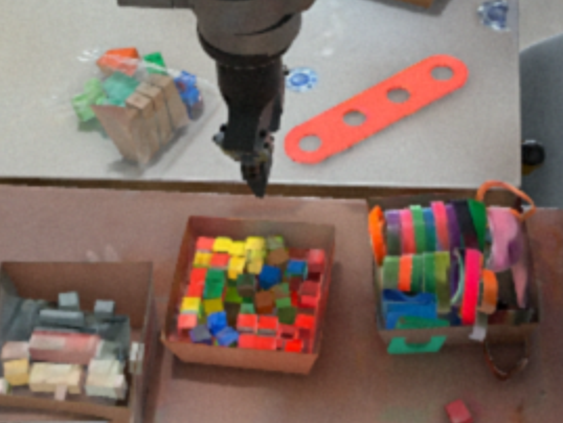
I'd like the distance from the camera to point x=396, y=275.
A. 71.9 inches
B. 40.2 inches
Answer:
B
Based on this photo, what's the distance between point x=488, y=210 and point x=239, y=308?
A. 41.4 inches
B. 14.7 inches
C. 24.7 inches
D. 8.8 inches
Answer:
D
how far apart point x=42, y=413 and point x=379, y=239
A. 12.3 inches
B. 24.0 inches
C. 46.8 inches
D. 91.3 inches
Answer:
A
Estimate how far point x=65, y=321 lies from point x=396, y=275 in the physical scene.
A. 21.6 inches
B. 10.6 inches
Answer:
B
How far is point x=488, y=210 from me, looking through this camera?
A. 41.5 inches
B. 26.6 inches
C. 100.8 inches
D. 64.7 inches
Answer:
A
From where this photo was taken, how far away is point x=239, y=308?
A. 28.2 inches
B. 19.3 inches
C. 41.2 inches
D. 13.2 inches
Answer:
C
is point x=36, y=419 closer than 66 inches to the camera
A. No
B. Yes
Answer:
B
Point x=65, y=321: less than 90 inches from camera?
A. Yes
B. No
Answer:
A
